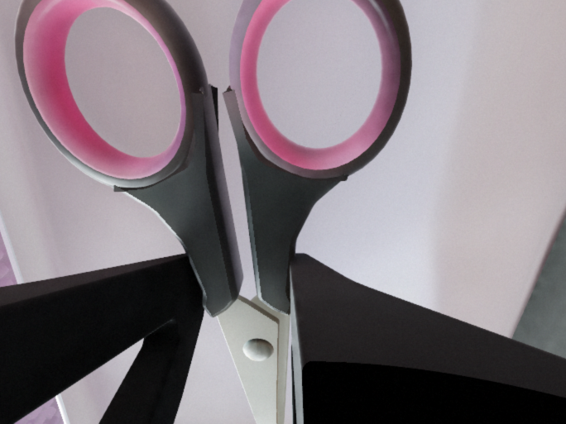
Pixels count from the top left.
[INFO] range to pixel (559, 295) from gripper tips: 4.2 inches
[INFO] claw tip to pixel (528, 334) distance: 4.4 inches
